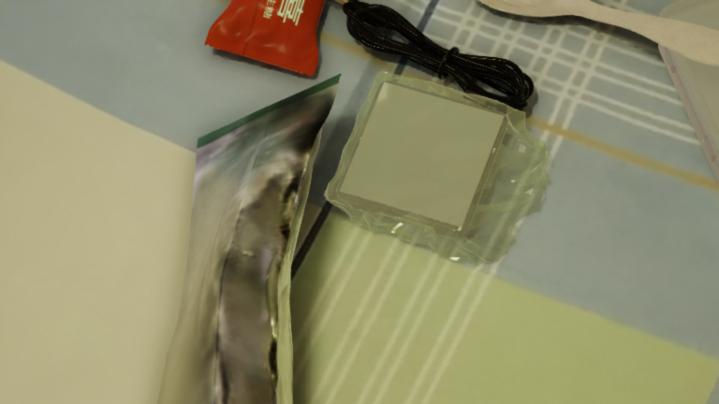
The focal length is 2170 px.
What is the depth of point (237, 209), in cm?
82.9
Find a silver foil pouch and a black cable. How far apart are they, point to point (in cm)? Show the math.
Silver foil pouch: at (269, 179), depth ≈ 83.2 cm
Black cable: at (457, 71), depth ≈ 89.6 cm
Gap across the image ≈ 8.7 cm
Depth gap = 89.6 - 83.2 = 6.4 cm
Straight-line distance = sqrt(gap across the image^2 + depth gap^2) = sqrt(8.7^2 + 6.4^2) = 10.8 cm
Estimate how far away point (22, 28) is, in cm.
93.9
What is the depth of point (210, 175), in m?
0.889
